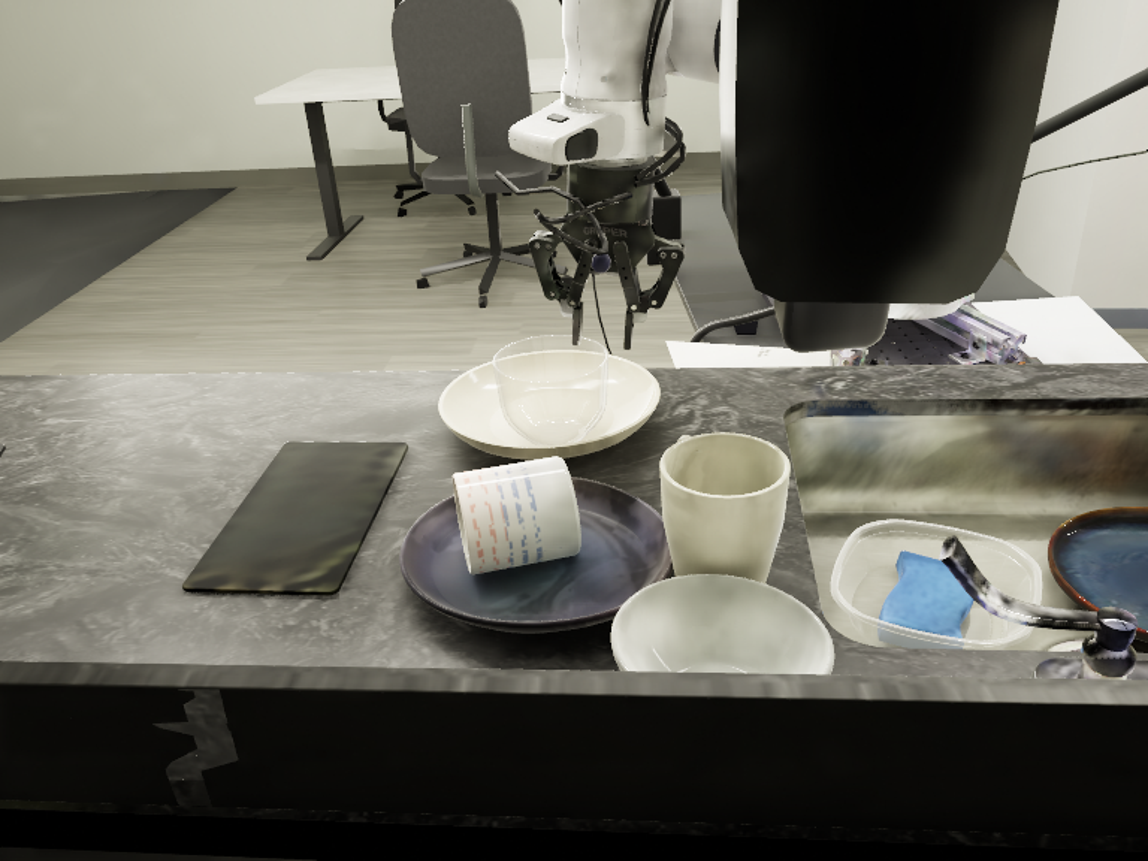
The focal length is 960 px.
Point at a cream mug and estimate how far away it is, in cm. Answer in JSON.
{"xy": [730, 505], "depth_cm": 65.7}
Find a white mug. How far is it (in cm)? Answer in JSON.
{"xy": [535, 498], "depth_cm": 73.8}
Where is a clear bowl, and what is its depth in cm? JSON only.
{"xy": [556, 402], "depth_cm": 88.9}
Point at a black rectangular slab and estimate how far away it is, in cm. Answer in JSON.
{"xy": [301, 505], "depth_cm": 88.5}
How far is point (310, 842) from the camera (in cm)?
59.0
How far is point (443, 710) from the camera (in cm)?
53.5
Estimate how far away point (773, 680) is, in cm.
52.1
